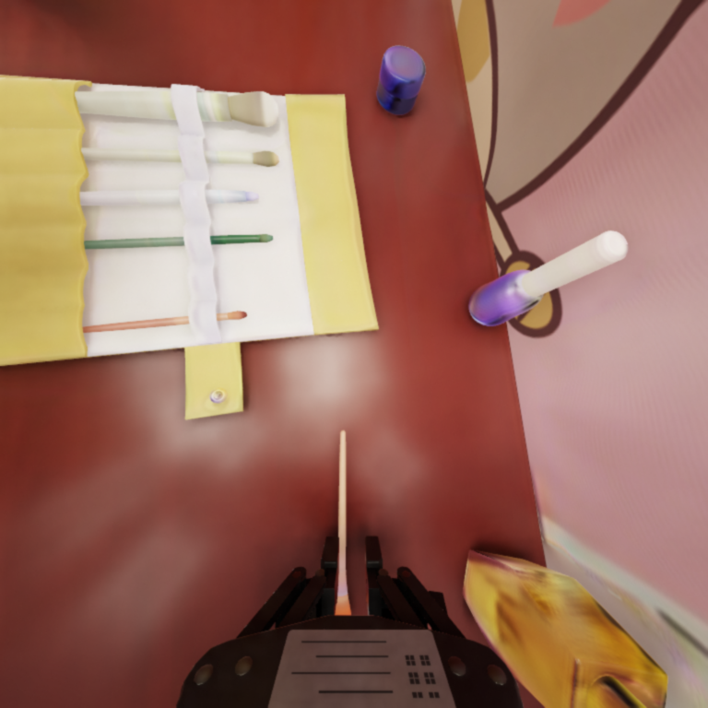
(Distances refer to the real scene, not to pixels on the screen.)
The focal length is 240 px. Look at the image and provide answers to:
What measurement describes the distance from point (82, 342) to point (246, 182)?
142mm

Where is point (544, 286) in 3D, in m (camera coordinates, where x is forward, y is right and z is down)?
(0.133, 0.107, -0.038)

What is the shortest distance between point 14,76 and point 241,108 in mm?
143

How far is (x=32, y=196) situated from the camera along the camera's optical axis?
13.7 cm

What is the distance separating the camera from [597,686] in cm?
9.0

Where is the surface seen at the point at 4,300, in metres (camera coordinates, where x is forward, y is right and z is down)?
(0.131, -0.194, -0.030)

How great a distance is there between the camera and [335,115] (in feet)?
0.605

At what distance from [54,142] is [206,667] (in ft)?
0.890

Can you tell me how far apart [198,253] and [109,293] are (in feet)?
0.187

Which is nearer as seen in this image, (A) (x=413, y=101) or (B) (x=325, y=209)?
(B) (x=325, y=209)

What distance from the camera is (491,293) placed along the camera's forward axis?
15.9 cm

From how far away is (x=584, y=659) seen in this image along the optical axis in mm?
93

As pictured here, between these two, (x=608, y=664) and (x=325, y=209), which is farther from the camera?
(x=325, y=209)

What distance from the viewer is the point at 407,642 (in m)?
0.072

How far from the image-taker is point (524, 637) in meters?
0.112

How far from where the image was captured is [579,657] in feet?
0.307

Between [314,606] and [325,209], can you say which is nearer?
[314,606]
